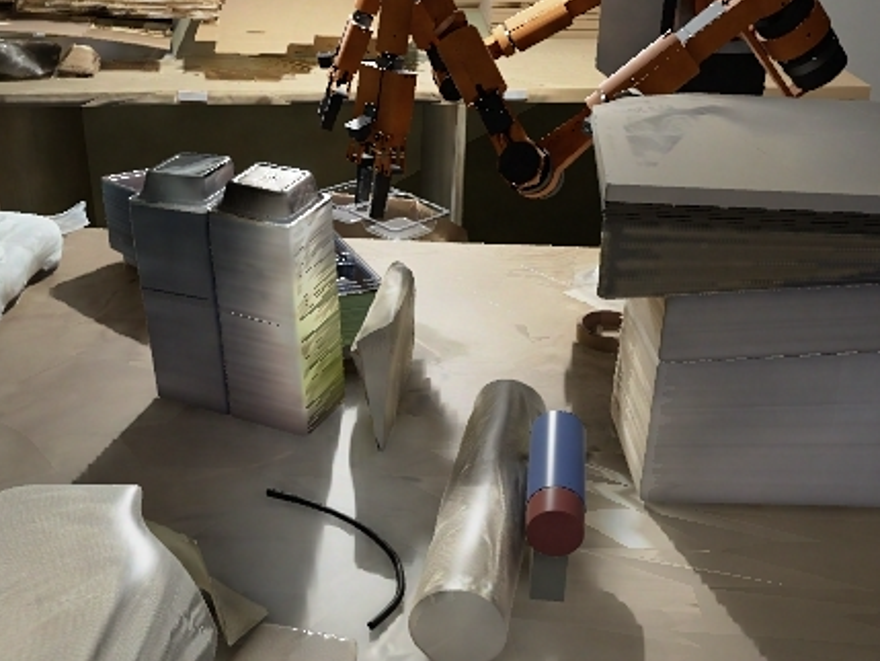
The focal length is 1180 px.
The blue cylinder at pixel (554, 501) is approximately 2.1 in in width.
The image puts the rectangular block at pixel (823, 165) at a depth of 44.8 in.
